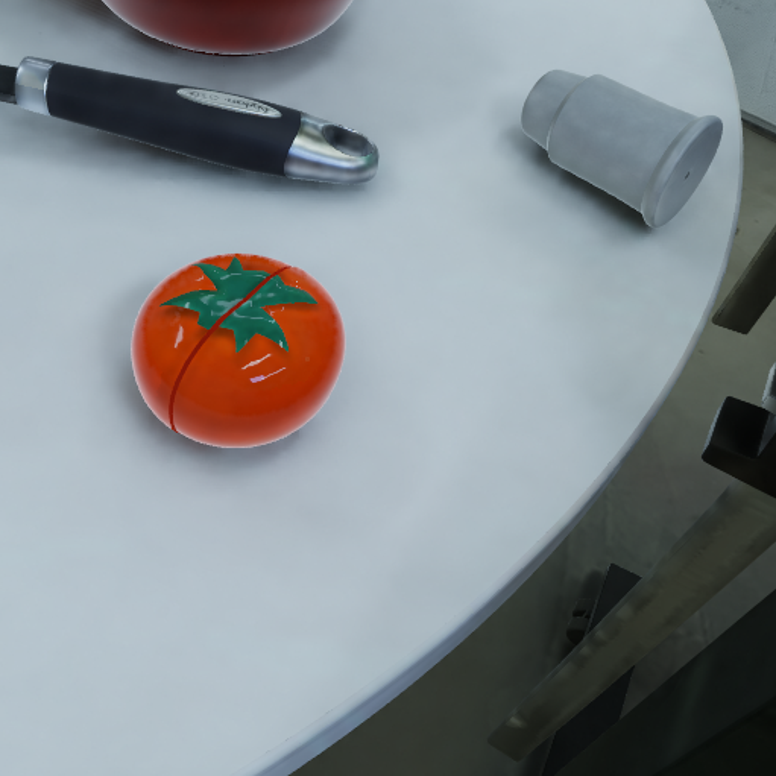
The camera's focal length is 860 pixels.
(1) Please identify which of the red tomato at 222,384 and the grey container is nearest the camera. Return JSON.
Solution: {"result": "red tomato"}
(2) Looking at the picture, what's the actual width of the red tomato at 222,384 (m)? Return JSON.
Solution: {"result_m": 0.056}
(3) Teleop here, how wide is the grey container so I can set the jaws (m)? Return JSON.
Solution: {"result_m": 0.038}
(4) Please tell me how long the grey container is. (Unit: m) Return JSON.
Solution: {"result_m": 0.075}
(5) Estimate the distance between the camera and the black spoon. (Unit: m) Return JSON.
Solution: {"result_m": 0.305}
